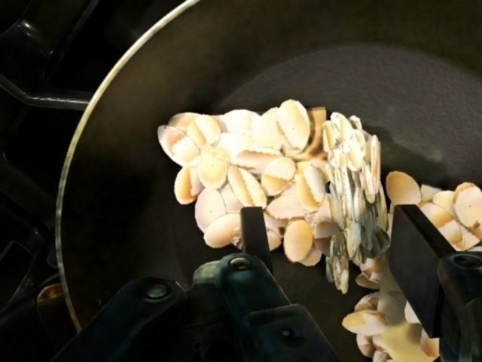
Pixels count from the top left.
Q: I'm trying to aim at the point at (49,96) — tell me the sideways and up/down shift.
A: Left by 98 mm; up by 27 mm.
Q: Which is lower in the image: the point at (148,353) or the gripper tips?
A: The point at (148,353).
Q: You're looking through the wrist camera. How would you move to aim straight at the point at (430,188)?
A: Right by 42 mm; up by 1 mm.
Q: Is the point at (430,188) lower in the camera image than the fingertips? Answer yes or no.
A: No.
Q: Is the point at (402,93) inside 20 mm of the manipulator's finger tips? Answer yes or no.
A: No.
